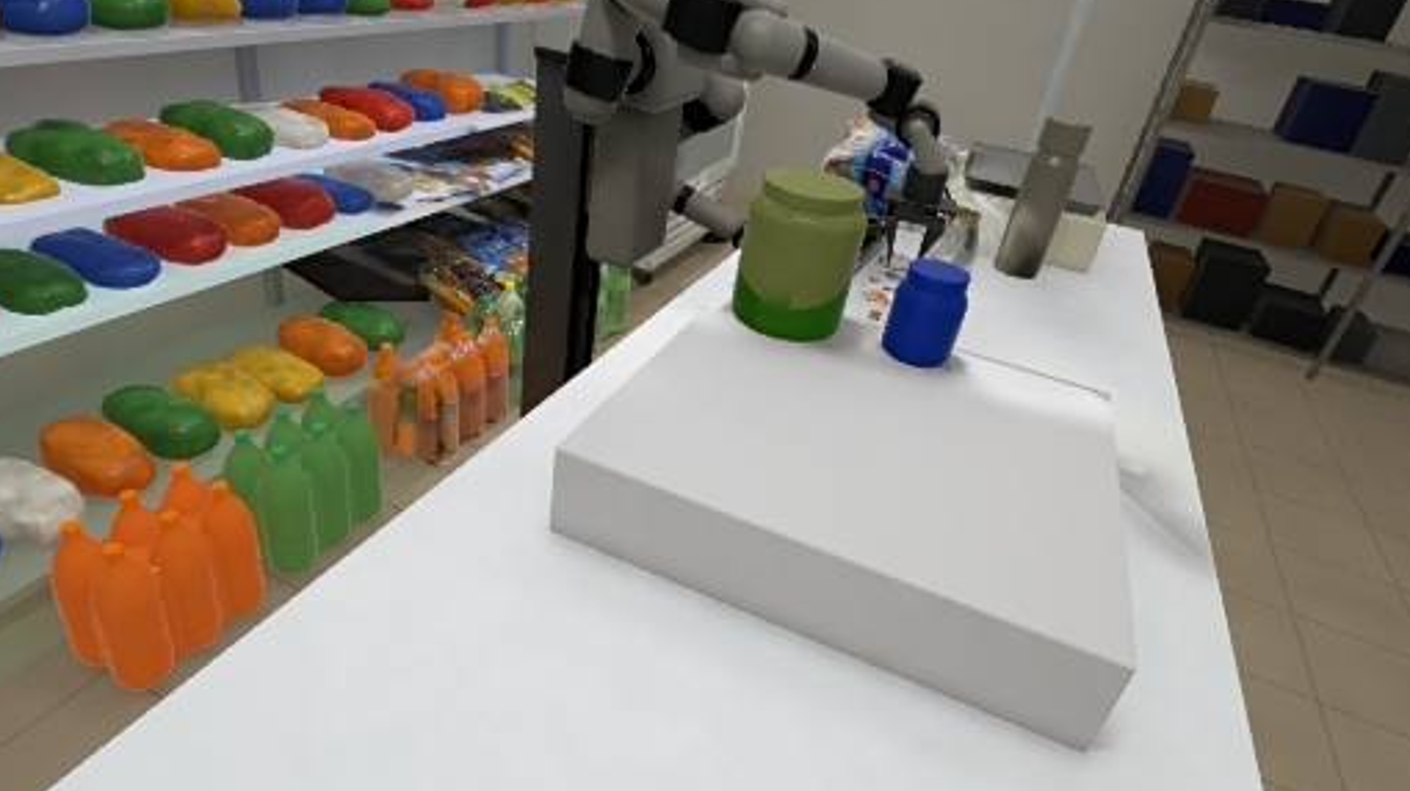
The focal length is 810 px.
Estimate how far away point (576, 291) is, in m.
1.546
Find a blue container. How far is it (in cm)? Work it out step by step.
Position in the image: (908, 336)
Endpoints: (909, 364), (944, 260)
Apparent size = √((944 − 909)² + (364 − 260)²) = 110 px
True size ≈ 10.8 cm
Distance = focal length × true size / apparent size = 810 × 10.8 / 110 = 79.5 cm
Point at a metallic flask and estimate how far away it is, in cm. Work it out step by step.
Position in the image: (1038, 222)
Endpoints: (1014, 276), (1071, 116)
Apparent size = √((1071 − 1014)² + (276 − 116)²) = 170 px
True size ≈ 25.4 cm
Distance = focal length × true size / apparent size = 810 × 25.4 / 170 = 121.0 cm
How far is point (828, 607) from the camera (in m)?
0.579
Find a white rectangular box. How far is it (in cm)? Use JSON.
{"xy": [1016, 593], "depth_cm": 54.7}
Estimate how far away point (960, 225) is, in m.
1.305
